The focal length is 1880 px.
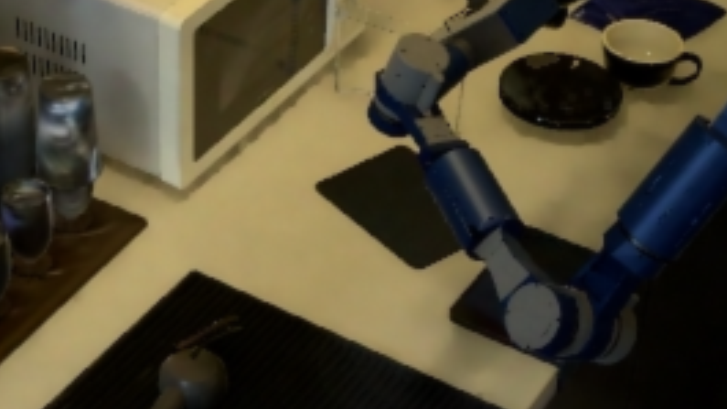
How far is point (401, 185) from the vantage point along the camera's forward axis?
230.3 cm

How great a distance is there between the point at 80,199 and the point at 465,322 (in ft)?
1.52

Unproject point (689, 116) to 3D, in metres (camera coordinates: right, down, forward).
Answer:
(0.422, -0.114, 2.456)

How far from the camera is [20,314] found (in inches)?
81.58

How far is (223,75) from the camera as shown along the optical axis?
223.8 cm

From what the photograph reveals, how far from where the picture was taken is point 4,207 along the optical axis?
2067mm

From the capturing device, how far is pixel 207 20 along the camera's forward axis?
2.15 metres

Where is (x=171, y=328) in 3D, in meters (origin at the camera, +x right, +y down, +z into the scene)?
(-0.212, 0.136, 2.073)

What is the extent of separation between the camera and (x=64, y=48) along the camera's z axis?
2.23 metres

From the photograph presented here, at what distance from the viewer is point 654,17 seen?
103.06 inches

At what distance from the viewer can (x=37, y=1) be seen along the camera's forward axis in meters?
2.21

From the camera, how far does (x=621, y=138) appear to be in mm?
2410

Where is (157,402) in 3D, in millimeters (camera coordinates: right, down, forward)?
(-213, 204, 1946)
